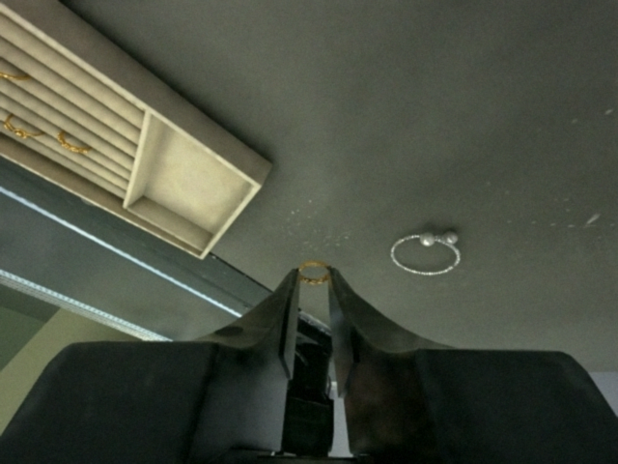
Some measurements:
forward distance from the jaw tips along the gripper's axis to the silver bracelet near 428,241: 44 mm.
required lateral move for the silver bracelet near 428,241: Right.
